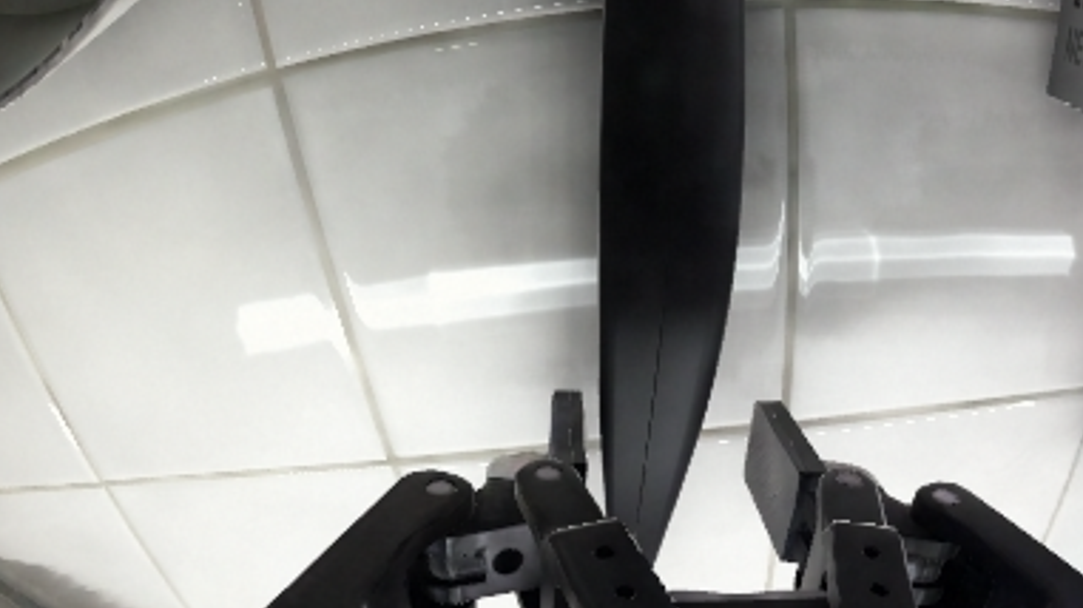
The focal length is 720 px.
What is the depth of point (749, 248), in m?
0.161
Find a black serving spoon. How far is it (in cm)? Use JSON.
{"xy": [655, 52], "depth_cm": 11.6}
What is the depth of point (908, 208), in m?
0.153
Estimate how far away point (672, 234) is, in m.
0.129
